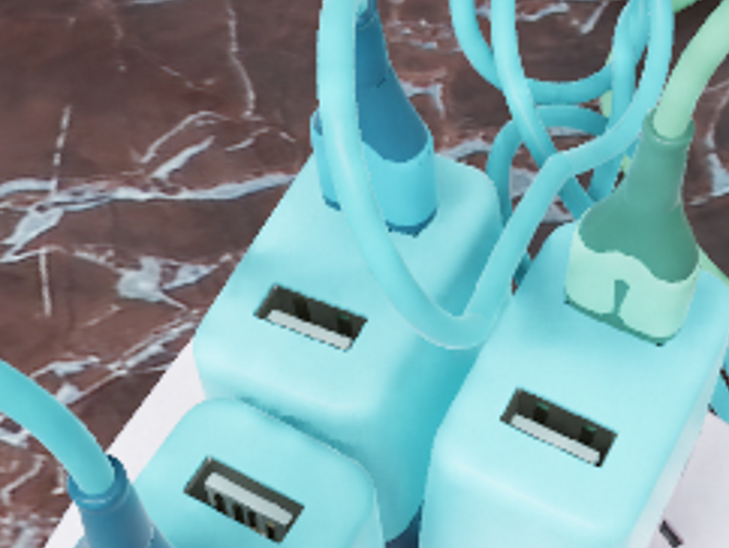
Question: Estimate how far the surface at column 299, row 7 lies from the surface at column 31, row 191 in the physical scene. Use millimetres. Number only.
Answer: 62

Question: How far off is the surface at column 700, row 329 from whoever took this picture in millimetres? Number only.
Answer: 217

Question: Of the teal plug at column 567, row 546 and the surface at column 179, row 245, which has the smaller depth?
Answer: teal plug at column 567, row 546

